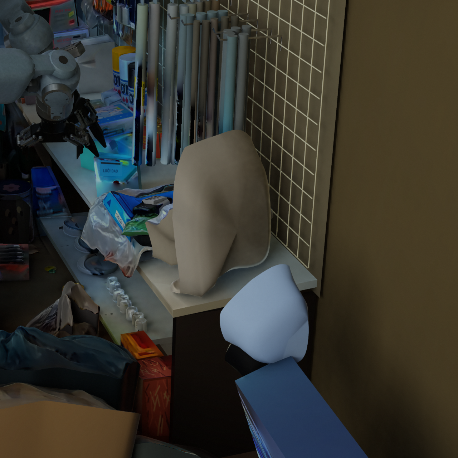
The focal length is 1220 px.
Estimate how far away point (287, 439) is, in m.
1.903
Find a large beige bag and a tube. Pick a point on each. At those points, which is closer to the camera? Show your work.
Large beige bag: at (204, 211), depth ≈ 229.2 cm
Tube: at (166, 147), depth ≈ 271.5 cm
Depths: 229.2 < 271.5
Closer: large beige bag
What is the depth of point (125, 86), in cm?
311.6
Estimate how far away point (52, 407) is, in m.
1.991
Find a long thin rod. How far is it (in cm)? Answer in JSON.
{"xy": [212, 89], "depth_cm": 253.6}
